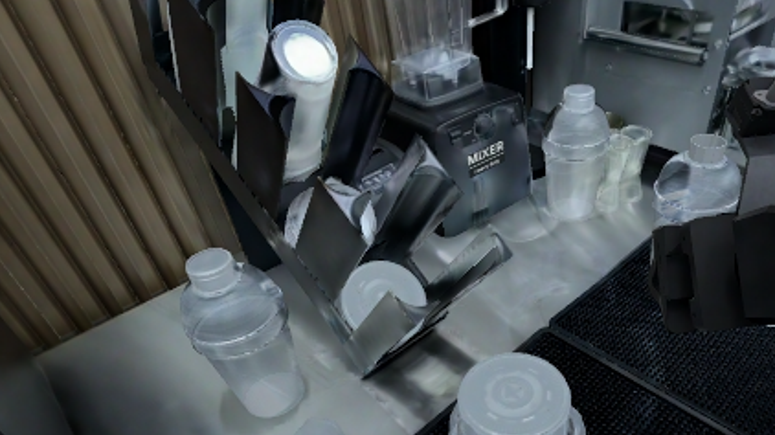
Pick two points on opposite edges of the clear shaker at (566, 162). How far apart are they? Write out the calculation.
Actual span ≈ 8.2 cm
Edge pixels: (545, 162), (604, 162)
Apparent span = 604 - 545 = 59 px
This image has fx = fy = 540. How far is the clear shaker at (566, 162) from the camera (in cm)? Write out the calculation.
Depth = focal length * actual span / apparent span = 540 * 8.2 / 59 = 75.1 cm
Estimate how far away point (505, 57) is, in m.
0.876
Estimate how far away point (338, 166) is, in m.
0.617
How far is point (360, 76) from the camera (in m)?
0.490
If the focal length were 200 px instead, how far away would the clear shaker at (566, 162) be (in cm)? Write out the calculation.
Depth = focal length * actual span / apparent span = 200 * 8.2 / 59 = 27.8 cm
